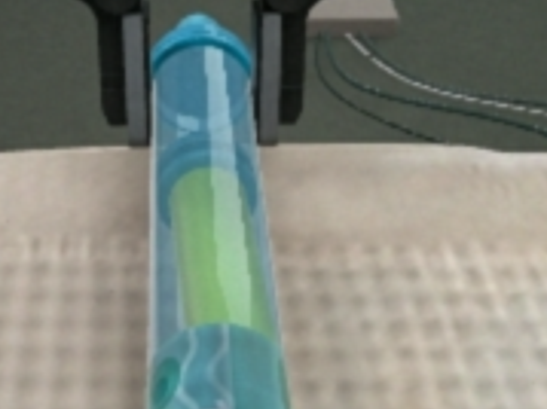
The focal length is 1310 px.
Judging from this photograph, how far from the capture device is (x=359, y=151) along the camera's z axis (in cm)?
40.3

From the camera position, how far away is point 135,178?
0.382 metres

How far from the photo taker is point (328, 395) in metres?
0.299

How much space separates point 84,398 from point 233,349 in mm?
62

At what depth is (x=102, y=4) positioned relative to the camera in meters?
0.342

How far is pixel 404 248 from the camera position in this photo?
1.160 ft

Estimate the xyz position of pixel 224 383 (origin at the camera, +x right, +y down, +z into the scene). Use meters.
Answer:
(-0.009, 0.033, 0.239)

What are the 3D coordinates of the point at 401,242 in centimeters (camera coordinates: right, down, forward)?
(3.5, 1.0, 35.6)

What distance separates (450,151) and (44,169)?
123 mm

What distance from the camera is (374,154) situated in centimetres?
40.1

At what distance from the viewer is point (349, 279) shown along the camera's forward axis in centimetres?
34.0

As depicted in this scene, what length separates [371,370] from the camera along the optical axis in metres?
0.308

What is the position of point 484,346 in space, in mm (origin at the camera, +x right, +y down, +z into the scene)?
(51, 34, 317)

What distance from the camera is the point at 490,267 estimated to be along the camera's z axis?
0.347 meters
